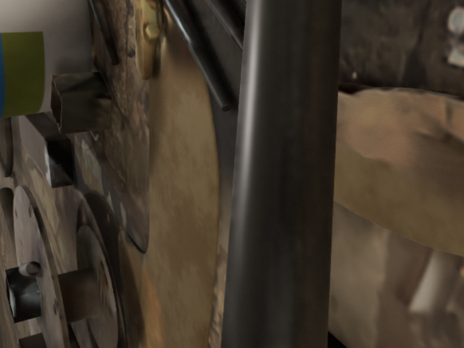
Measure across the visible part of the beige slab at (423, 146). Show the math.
Physical size ≈ 7.4 cm
Edge pixels: (406, 237), (435, 91)
Size in pixels = √((435 − 406)² + (237 − 91)²) = 149 px
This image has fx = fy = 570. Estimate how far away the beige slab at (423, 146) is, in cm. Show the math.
Distance from the camera = focal length × physical size ÷ size in pixels = 570 × 7.4 ÷ 149 = 28.3 cm
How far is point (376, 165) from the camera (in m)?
0.29
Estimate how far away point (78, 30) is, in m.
0.76
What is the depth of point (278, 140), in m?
0.07
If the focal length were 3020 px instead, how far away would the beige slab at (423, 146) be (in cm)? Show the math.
Distance from the camera = focal length × physical size ÷ size in pixels = 3020 × 7.4 ÷ 149 = 150.0 cm
